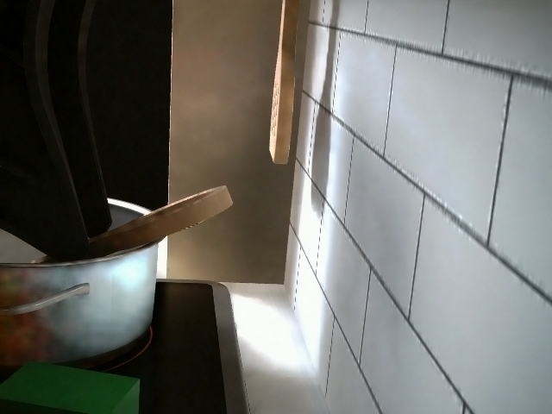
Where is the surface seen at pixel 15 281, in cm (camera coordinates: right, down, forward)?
(-9.9, 2.9, 32.4)

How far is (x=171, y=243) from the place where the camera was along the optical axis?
0.48 meters

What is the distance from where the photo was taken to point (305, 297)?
415 millimetres

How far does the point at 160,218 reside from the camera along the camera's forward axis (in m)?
0.35

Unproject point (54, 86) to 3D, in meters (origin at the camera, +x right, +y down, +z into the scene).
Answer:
(-0.097, -0.053, 0.373)

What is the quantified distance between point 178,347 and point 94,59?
198.1 cm

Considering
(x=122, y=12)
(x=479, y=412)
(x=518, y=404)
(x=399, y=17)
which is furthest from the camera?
(x=122, y=12)

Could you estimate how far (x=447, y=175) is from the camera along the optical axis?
0.696ft

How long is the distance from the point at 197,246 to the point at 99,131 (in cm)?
189.3

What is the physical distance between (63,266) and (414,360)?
0.15m

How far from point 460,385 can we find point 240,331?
23.2 cm

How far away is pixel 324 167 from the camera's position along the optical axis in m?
0.38

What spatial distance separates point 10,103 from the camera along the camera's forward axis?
326 mm

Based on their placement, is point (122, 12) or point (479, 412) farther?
point (122, 12)

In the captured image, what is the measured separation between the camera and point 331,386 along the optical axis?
34.2 centimetres

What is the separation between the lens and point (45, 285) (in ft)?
1.07

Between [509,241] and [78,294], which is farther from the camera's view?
[78,294]
